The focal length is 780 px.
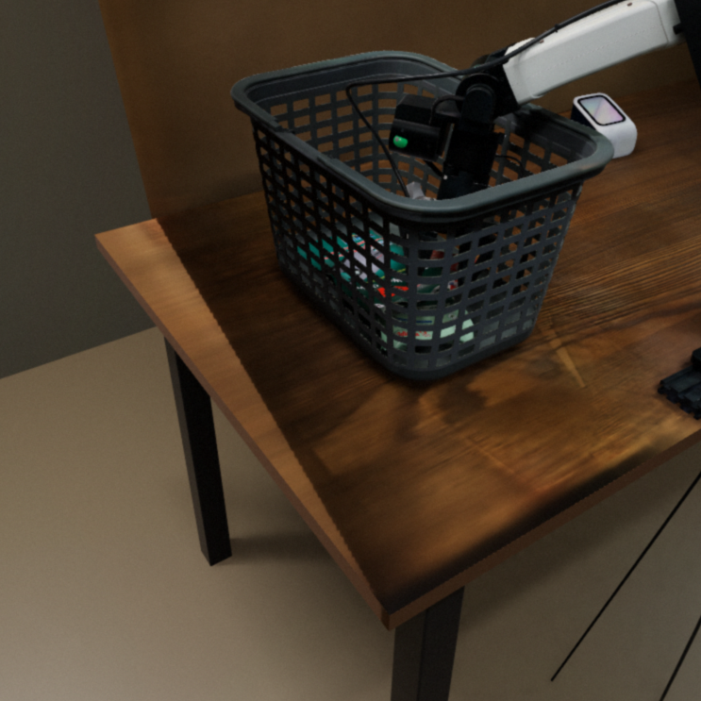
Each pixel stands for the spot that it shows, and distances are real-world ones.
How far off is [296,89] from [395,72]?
0.155 m

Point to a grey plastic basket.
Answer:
(584, 145)

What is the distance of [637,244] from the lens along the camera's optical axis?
1.220m

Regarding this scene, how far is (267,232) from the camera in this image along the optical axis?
4.085ft

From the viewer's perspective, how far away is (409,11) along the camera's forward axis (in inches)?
52.40

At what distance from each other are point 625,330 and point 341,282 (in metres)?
0.400

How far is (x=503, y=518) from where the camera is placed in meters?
0.788

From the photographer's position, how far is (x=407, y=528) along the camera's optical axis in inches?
30.63

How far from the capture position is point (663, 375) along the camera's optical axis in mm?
966

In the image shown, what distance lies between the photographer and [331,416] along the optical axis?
0.906 meters

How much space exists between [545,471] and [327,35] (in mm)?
821

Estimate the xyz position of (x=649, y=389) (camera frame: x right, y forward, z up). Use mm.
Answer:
(366, 945, -47)

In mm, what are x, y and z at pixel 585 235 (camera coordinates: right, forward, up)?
(380, 1243, 186)

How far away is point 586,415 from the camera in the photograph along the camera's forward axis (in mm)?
908

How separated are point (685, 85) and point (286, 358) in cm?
136.0

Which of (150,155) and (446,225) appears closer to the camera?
(446,225)

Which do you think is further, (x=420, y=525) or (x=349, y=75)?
(x=349, y=75)

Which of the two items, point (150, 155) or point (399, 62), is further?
point (150, 155)
